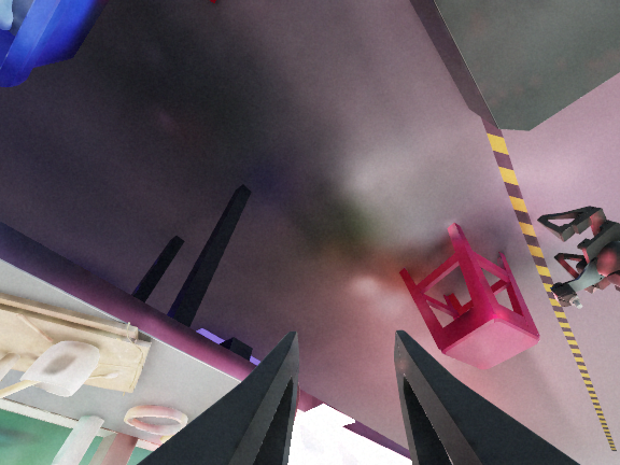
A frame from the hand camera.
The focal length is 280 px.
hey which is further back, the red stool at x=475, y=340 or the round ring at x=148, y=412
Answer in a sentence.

The red stool is deeper.

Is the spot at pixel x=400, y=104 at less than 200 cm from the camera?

Yep

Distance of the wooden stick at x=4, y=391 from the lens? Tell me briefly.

Maybe 26.9 cm.

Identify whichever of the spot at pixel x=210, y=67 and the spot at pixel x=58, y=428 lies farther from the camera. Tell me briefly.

the spot at pixel x=210, y=67

